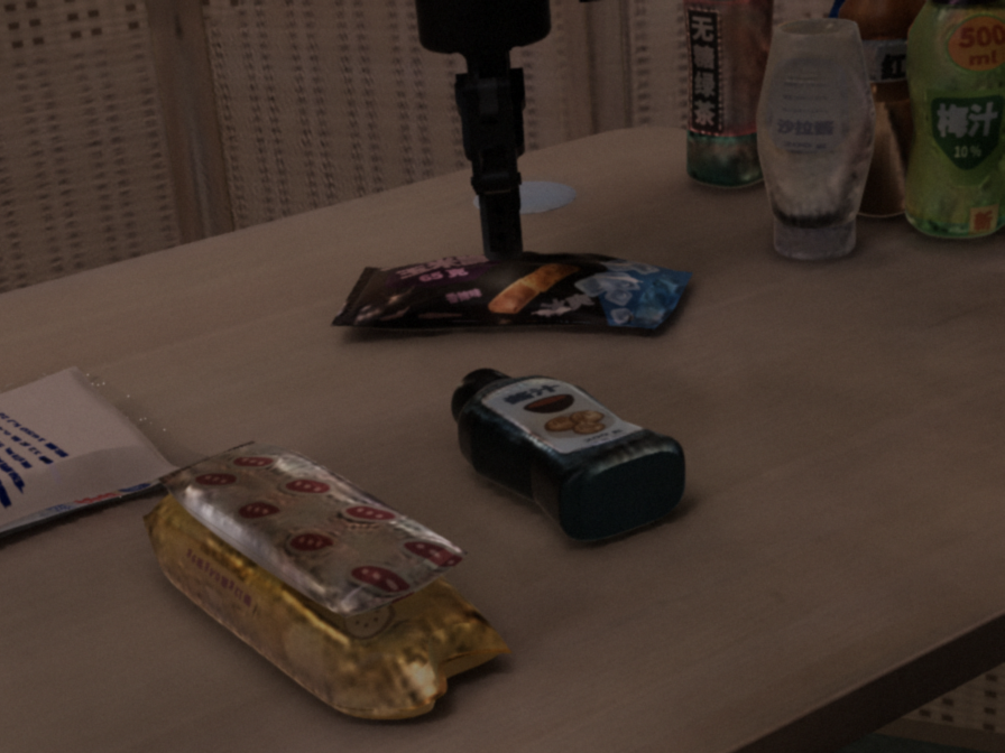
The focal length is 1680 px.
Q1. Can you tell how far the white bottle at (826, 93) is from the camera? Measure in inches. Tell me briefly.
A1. I'd estimate 39.7 inches.

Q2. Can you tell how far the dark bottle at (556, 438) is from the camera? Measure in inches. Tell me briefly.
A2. I'd estimate 29.9 inches.

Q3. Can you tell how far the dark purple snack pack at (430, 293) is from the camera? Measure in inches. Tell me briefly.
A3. I'd estimate 39.1 inches.

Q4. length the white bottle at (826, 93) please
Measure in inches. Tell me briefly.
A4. Around 5.1 inches long.

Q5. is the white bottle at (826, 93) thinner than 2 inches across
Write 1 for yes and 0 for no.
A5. 0

